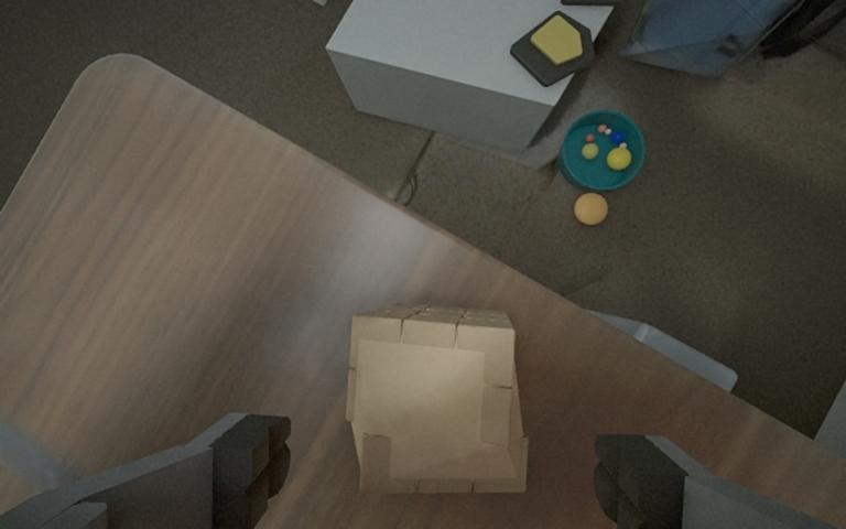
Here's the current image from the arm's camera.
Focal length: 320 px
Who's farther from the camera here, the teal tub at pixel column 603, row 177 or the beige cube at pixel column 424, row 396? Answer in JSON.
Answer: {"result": "teal tub"}
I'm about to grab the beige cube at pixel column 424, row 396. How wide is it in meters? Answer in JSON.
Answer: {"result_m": 0.057}
